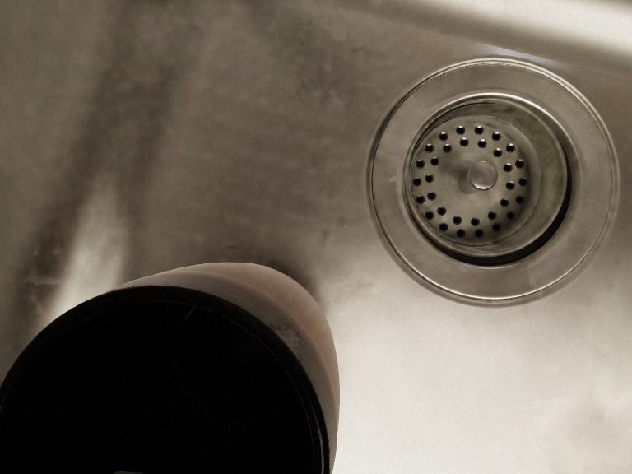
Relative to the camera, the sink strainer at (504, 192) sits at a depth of 233 mm.
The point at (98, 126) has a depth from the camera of 201 mm.
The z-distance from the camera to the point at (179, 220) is 214 mm.
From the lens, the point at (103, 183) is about 207 mm away.
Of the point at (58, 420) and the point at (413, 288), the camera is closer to the point at (58, 420).
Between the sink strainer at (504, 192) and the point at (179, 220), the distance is 173 mm.
